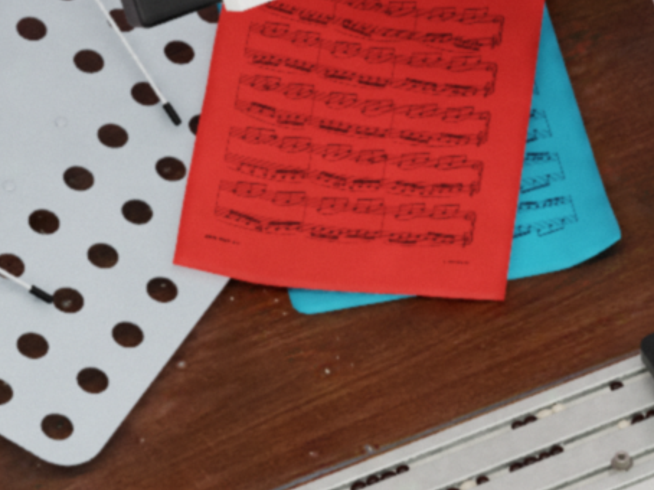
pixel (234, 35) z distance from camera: 3.16 meters.
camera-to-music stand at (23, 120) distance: 3.09 meters.
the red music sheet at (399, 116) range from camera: 3.14 meters.
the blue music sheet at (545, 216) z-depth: 3.08 meters.
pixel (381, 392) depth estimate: 2.99 meters.
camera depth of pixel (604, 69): 3.17 meters.
